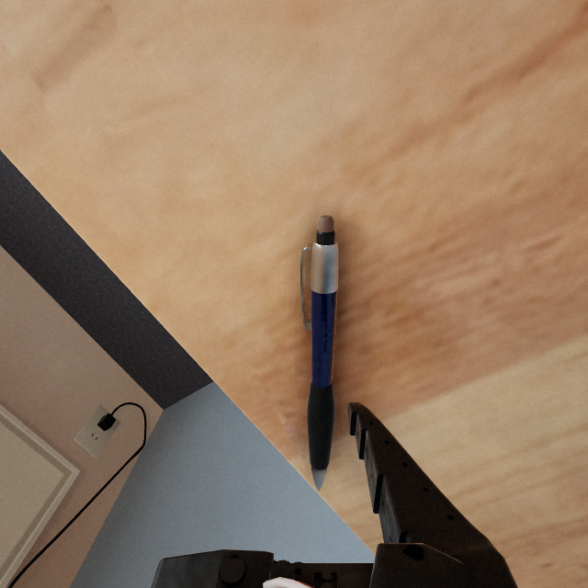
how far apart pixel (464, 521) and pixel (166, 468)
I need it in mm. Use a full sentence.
Measured in 3D, the distance from pixel (464, 521) to pixel (166, 468) is 914mm.
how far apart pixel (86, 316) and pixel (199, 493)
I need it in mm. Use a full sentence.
Measured in 3D, the distance from pixel (86, 316) to pixel (199, 493) is 578mm.
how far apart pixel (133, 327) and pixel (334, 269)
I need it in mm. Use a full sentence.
Measured in 3D, the distance from pixel (133, 327) to pixel (334, 269) is 1018mm.
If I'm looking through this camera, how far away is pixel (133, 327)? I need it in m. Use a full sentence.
Looking through the camera, pixel (133, 327) is about 1.071m away.
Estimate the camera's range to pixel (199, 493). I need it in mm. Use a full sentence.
The camera sees pixel (199, 493) at a depth of 743mm.
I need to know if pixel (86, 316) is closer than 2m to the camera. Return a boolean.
True
